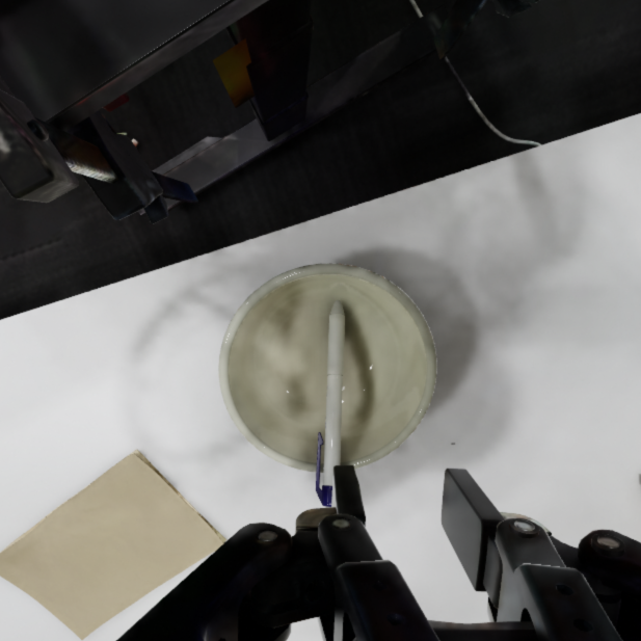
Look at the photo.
[request] The white pen at (335,397) — depth?
1) 0.147 m
2) 0.036 m
3) 0.072 m
4) 0.297 m
[reply] 4) 0.297 m
[request] The brown paper at (110,560) — depth?
1) 0.369 m
2) 0.535 m
3) 0.776 m
[reply] 1) 0.369 m
[request] The spot at pixel (448,29) — depth?
1) 0.350 m
2) 0.195 m
[reply] 1) 0.350 m
[request] The spot at pixel (350,91) — depth?
1) 3.685 m
2) 0.453 m
3) 1.833 m
4) 0.911 m
[reply] 4) 0.911 m
[request] The spot at pixel (135,139) — depth?
1) 0.987 m
2) 0.629 m
3) 0.401 m
4) 0.255 m
[reply] 1) 0.987 m
[request] The spot at pixel (636,532) — depth?
1) 0.789 m
2) 0.382 m
[reply] 2) 0.382 m
[request] Seen from the camera, which is farther off, the spot at pixel (196,412) or the spot at pixel (3,213)?
1) the spot at pixel (196,412)
2) the spot at pixel (3,213)
[reply] 2) the spot at pixel (3,213)
